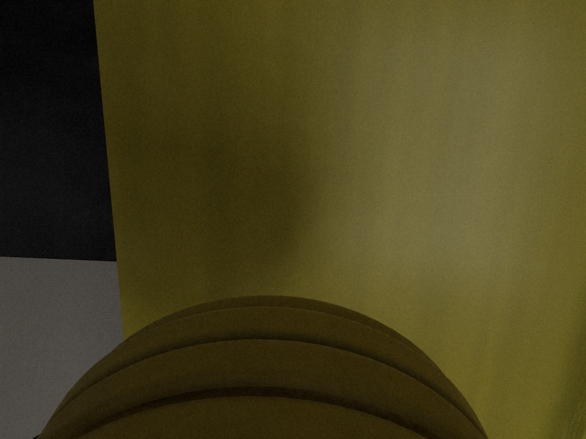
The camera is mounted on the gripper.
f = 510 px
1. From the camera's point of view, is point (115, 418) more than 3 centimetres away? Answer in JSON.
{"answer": true}
